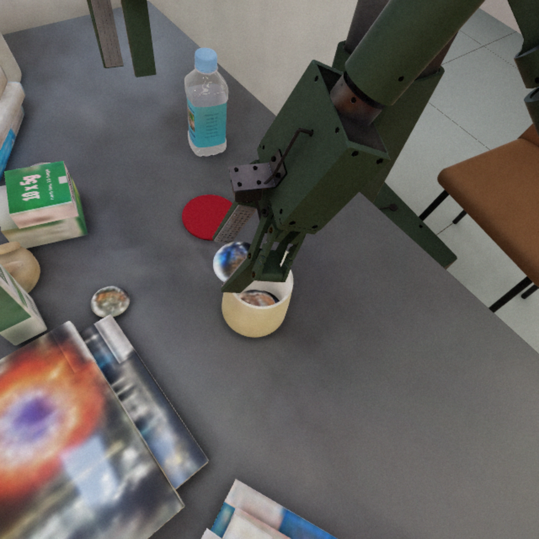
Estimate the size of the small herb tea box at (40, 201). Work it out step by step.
True size ≈ 8.2 cm
Endpoints: (33, 165), (45, 223)
Apparent size = √((45 − 33)² + (223 − 165)²) = 59 px
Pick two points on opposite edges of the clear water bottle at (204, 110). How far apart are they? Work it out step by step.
True size ≈ 6.0 cm
Endpoints: (188, 110), (226, 110)
Apparent size = 226 − 188 = 38 px
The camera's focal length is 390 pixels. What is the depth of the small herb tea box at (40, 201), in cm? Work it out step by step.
Depth = focal length × true size / apparent size = 390 × 8.2 / 59 = 54.2 cm
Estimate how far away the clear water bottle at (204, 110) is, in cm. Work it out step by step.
Depth = focal length × true size / apparent size = 390 × 6.0 / 38 = 61.6 cm
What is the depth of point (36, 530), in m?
0.35
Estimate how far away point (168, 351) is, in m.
0.49
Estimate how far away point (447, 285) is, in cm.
60.2
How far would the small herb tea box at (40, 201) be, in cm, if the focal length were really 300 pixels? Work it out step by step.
Depth = focal length × true size / apparent size = 300 × 8.2 / 59 = 41.7 cm
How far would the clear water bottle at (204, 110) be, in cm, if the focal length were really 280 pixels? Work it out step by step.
Depth = focal length × true size / apparent size = 280 × 6.0 / 38 = 44.2 cm
